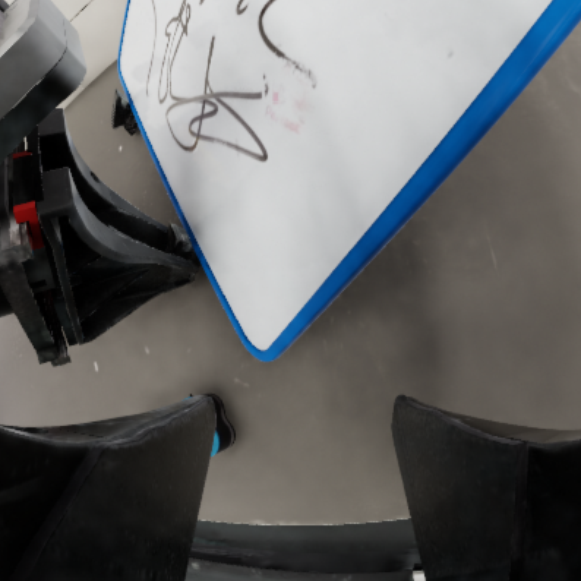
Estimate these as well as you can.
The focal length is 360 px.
State how much farther from the camera pixel (231, 337) is than pixel (496, 457). Reply in plain English. Seen from the camera, pixel (231, 337) lies further off than pixel (496, 457) by about 16.4 centimetres.
What is the depth value of pixel (78, 316)? Reply in plain English. The depth of pixel (78, 316) is 15.4 centimetres.
From this vantage point, how far off is pixel (59, 334)? Reply in plain English. Seen from the camera, pixel (59, 334) lies at a depth of 15.5 centimetres.
I'd like to know the distance between pixel (376, 275) and pixel (78, 316). Reply in plain English. As the crow flies, pixel (376, 275) to pixel (78, 316) is 15.2 centimetres.
depth of pixel (376, 275)
Reply in plain English. Pixel (376, 275) lies at roughly 18.7 centimetres from the camera.
Of pixel (15, 286) and pixel (154, 274), which one is farther from the camera? Reply in plain English. Between pixel (154, 274) and pixel (15, 286), the greater distance from the camera belongs to pixel (154, 274).
